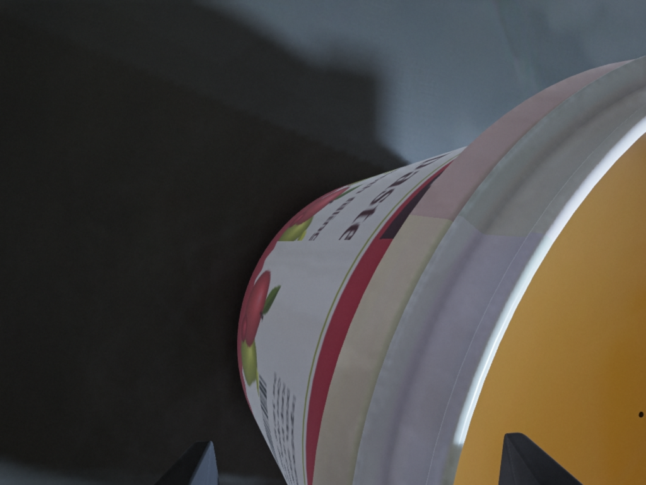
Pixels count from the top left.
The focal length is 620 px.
Which side would I find pixel (x=84, y=242) on relative to my fingers, left or right? -> left
Where's pixel (x=470, y=65) relative to the claw, left or right? -> right
How far is pixel (x=346, y=249) from where the fingertips are? A rough figure will do. Spell it out. -> seven centimetres
